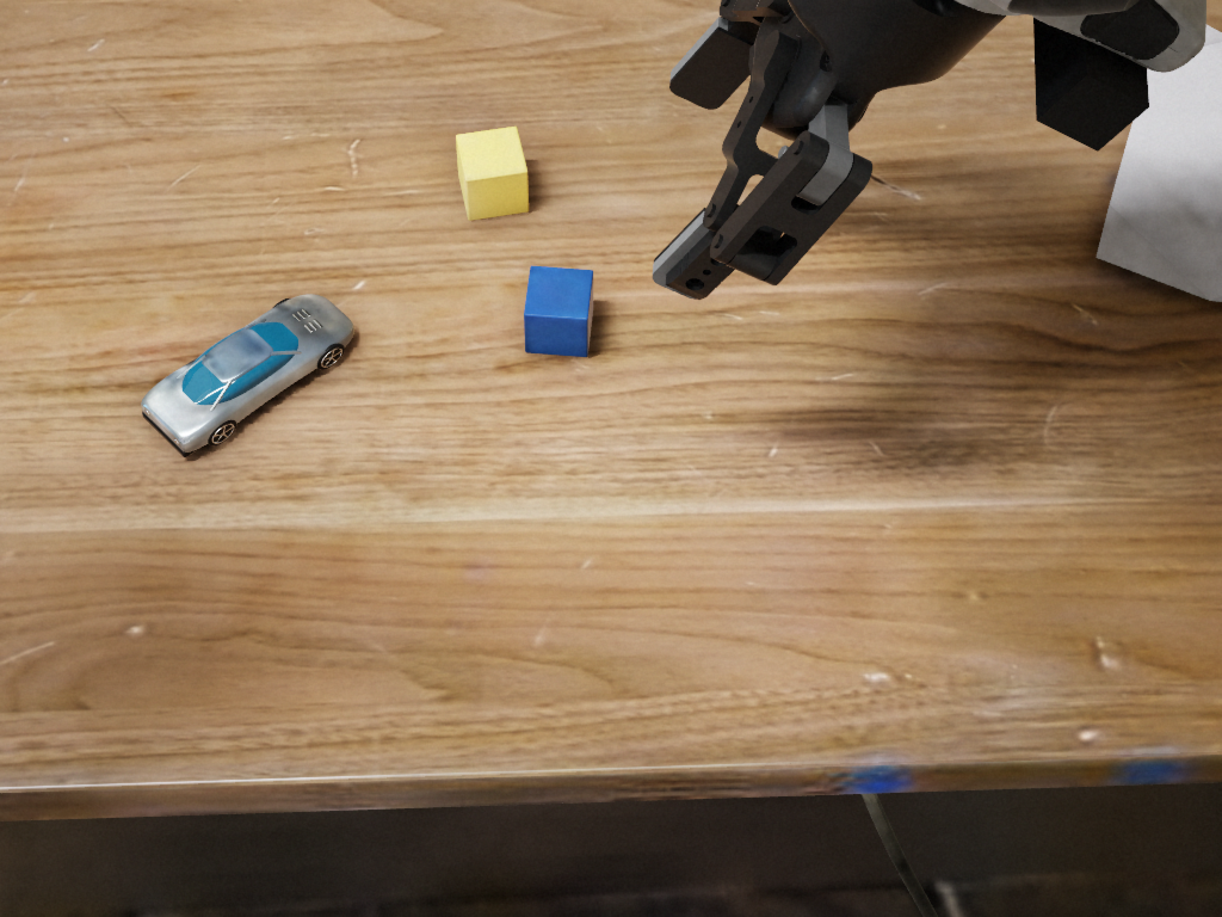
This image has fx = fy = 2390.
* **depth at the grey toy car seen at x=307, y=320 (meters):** 0.950
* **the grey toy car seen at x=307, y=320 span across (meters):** 0.029
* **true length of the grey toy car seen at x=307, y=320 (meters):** 0.089
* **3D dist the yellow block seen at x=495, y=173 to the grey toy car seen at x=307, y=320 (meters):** 0.100
